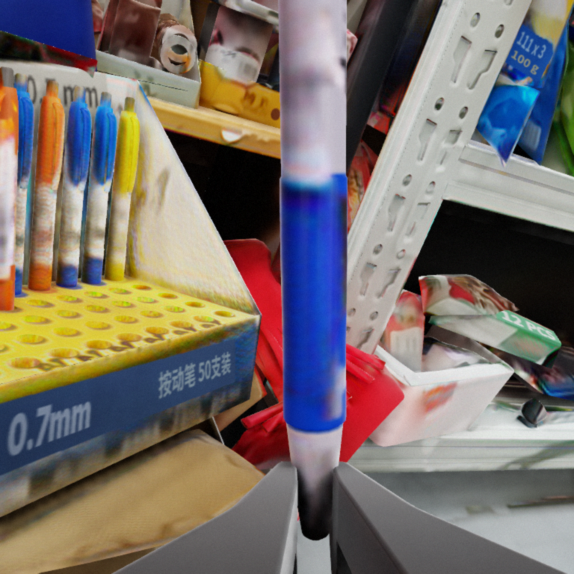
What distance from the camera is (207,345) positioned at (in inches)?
10.64

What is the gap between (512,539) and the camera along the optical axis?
0.969 meters

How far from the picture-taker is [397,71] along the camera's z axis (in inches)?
24.16

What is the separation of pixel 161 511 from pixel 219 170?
725 mm

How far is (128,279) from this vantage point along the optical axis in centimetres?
34.1

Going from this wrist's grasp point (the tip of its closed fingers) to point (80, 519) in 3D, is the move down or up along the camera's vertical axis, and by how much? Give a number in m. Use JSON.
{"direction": "down", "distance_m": 0.045}

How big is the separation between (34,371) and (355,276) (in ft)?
1.494

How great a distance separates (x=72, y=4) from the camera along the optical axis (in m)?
0.349

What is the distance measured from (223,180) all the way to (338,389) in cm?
83.8

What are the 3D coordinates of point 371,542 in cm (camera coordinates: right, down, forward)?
(0.9, 2.7, 6.4)

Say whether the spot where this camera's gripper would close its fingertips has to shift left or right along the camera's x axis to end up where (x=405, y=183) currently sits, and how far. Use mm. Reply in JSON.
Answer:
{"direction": "right", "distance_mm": 111}

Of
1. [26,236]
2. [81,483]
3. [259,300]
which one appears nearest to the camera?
[81,483]

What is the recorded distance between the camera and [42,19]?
1.114 feet

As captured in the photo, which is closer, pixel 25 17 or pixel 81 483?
pixel 81 483

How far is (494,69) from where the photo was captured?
56.9cm

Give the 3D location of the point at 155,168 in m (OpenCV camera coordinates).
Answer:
(-0.070, -0.063, 0.329)

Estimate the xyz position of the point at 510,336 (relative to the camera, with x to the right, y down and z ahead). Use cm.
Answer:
(28.8, 6.4, 79.5)

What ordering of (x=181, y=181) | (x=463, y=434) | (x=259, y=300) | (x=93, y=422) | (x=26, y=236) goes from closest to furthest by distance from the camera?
1. (x=93, y=422)
2. (x=26, y=236)
3. (x=181, y=181)
4. (x=259, y=300)
5. (x=463, y=434)

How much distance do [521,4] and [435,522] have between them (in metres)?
0.587

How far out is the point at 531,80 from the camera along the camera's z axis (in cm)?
59.6

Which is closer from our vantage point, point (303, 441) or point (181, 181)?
point (303, 441)

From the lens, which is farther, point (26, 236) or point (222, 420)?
point (222, 420)

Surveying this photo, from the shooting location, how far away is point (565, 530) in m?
1.038

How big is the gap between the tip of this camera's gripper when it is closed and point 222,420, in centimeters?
51.9

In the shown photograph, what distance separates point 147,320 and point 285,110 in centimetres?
19.7

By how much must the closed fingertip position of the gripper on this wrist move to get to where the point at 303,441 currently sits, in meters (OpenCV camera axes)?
(-0.002, -0.012, -0.011)

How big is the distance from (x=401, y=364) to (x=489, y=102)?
0.990 ft
